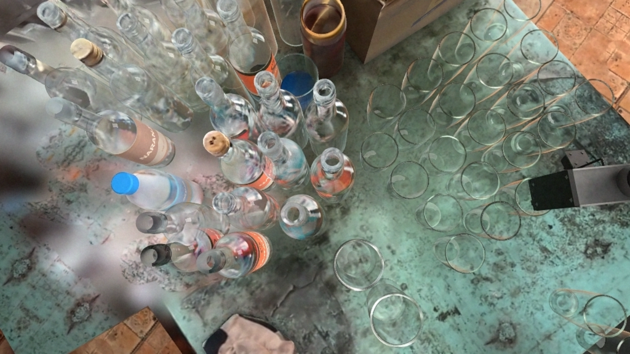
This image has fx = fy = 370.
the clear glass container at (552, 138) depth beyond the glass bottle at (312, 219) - 135 millimetres
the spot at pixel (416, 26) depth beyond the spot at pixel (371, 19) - 117 millimetres
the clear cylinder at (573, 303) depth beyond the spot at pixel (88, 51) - 127 millimetres
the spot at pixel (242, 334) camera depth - 663 millimetres
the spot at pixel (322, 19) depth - 635 millimetres
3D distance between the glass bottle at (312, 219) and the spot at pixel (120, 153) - 320 millimetres
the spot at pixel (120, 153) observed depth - 580 millimetres
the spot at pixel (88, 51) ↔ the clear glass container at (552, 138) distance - 721 millimetres
